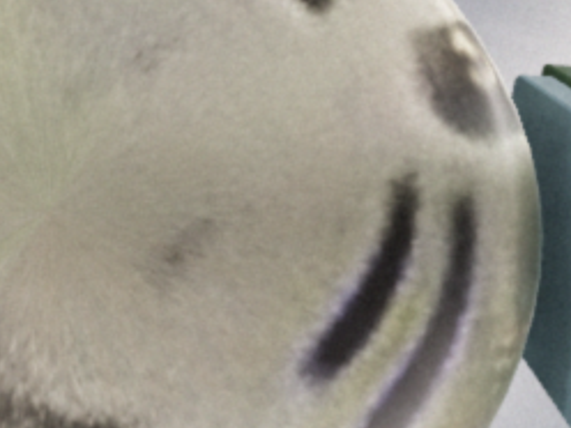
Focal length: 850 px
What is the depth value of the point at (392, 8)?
62 mm
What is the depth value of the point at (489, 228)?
63 mm
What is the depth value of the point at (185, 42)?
59 mm
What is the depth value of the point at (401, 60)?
61 mm
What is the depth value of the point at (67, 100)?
58 mm
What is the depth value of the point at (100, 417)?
59 mm
